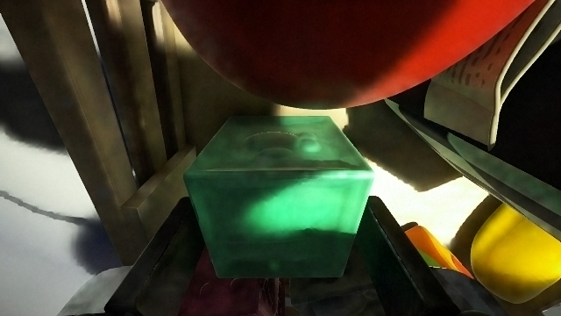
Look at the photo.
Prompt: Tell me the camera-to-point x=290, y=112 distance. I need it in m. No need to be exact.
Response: 0.09

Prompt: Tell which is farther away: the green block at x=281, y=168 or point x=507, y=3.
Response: green block at x=281, y=168

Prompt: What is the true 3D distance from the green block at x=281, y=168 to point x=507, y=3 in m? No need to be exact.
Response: 0.05

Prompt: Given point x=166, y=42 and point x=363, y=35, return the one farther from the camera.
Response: point x=166, y=42

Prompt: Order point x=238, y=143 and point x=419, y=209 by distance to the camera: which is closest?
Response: point x=238, y=143

